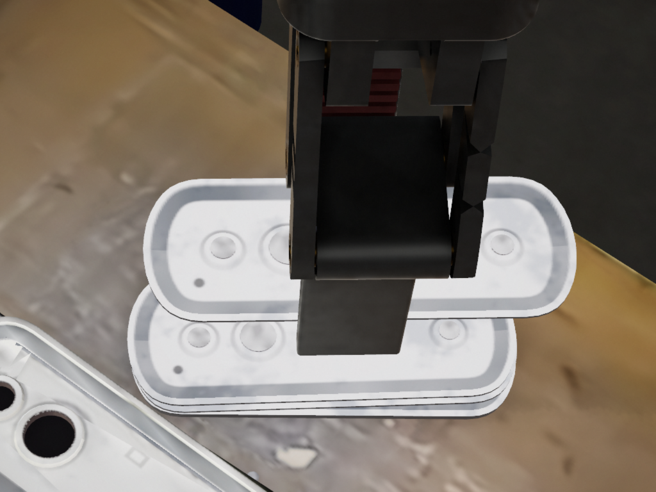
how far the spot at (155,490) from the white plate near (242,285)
50 mm
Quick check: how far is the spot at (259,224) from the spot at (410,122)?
91 mm
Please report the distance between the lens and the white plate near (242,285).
404 mm
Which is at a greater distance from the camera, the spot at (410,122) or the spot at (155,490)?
the spot at (155,490)
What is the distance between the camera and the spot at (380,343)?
395 mm
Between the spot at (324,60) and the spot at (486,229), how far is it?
141 mm
